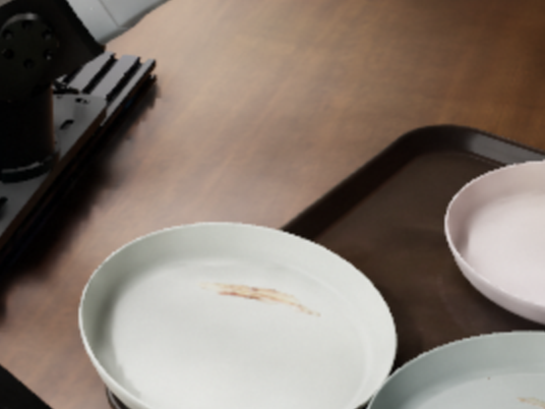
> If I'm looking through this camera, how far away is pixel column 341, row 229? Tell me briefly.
Roughly 109.9 cm from the viewpoint.
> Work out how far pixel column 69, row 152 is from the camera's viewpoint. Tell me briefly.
Close to 110.7 cm.
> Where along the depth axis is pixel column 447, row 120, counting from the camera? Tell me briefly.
It's 123.6 cm away.
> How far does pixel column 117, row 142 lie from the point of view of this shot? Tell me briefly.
119.3 cm or so.
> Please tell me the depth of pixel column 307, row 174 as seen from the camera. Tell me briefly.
I'd say 116.4 cm.
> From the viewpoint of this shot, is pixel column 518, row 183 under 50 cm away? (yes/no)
no
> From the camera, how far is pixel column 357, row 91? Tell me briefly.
127.1 cm from the camera.
